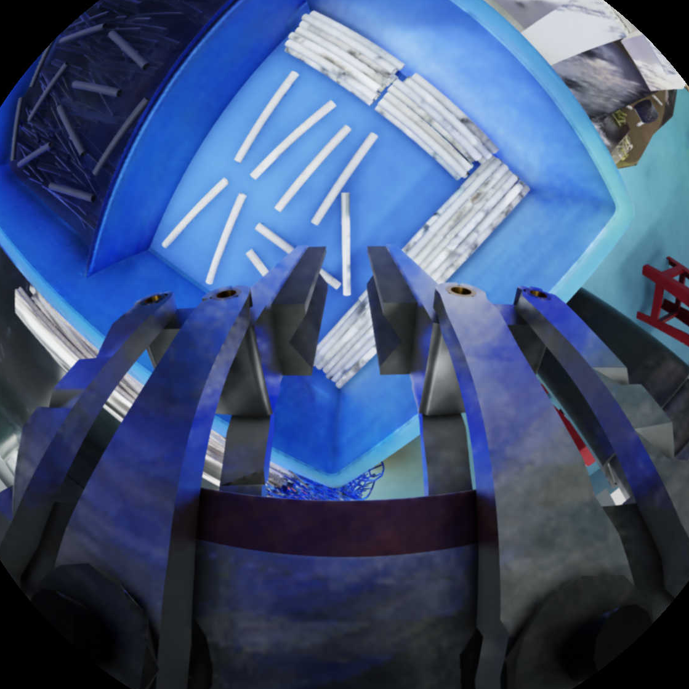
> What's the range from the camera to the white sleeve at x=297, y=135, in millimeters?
126 millimeters
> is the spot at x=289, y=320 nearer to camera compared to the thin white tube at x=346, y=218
yep
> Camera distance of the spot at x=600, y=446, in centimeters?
21.5 centimeters
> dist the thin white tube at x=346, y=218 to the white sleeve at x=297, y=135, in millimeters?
56 millimeters
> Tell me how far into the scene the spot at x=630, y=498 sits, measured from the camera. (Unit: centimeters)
14.9 centimeters
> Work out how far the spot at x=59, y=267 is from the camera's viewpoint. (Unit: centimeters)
9.4 centimeters
